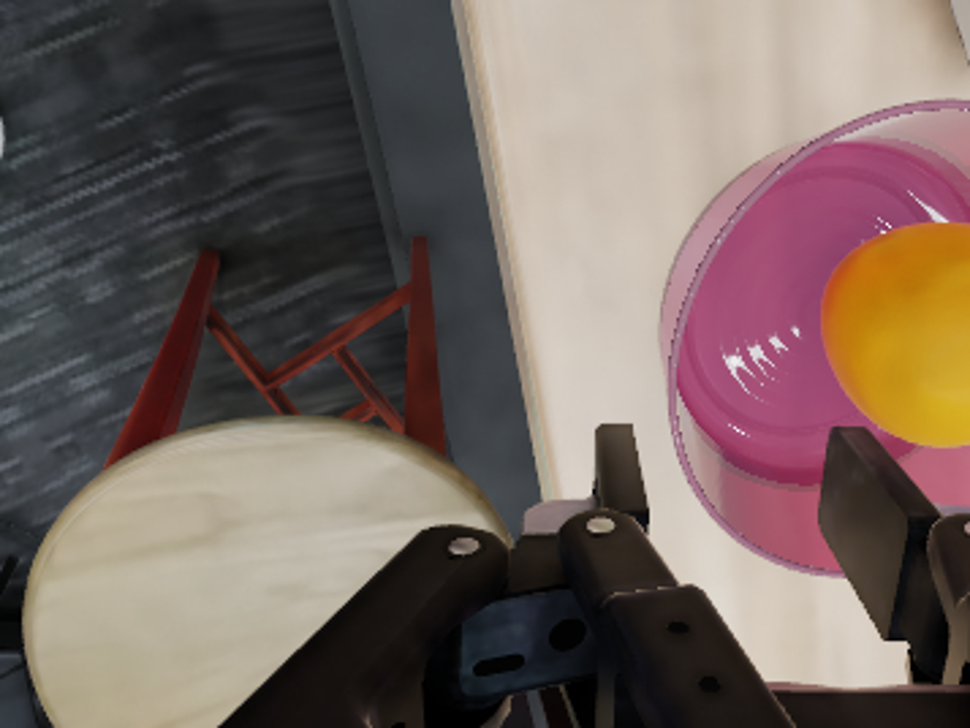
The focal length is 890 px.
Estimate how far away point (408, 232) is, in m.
1.227
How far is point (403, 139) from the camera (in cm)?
118.0
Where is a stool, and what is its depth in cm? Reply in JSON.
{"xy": [194, 558], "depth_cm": 58.4}
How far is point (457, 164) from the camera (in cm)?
120.6
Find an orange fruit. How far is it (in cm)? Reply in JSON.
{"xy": [906, 354], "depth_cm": 21.2}
